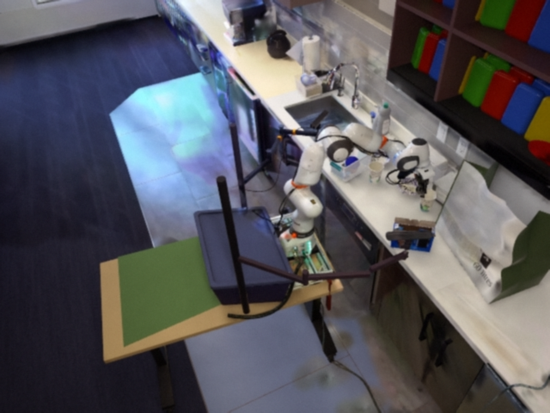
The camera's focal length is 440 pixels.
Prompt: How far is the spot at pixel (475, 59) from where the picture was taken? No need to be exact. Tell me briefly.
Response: It's about 1.9m away.

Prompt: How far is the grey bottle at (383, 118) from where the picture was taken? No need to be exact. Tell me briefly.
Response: It's about 2.9m away.

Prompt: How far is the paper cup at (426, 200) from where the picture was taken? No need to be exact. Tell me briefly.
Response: It's about 2.3m away.

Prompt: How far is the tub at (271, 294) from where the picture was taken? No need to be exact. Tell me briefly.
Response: It's about 2.1m away.

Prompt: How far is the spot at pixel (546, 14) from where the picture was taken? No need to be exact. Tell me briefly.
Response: It's about 1.5m away.

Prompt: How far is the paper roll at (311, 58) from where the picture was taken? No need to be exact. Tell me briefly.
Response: It's about 3.4m away.

